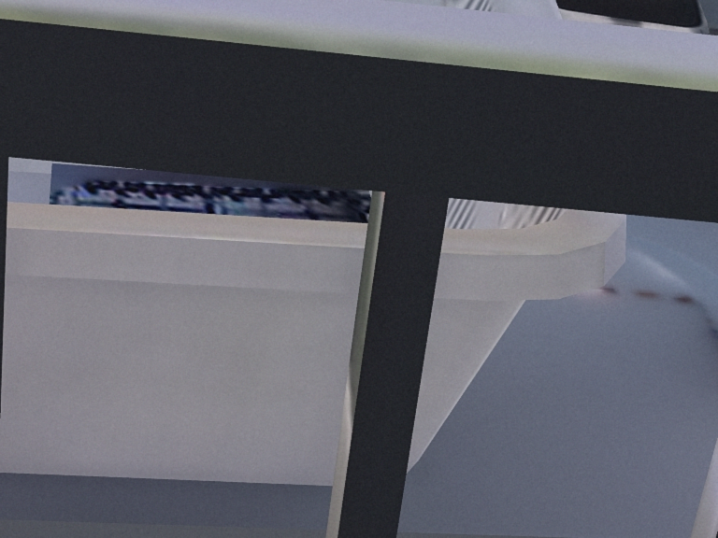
Is the gap between the camera and the point at 280,357 smaller than 30 cm? No
How far back from the lens is the point at 85,219? 58.1 cm
Estimate the camera's range to the point at 532,269. 59.8 cm
Compute the depth of the point at 232,261 in camera coordinates. 58.3 cm
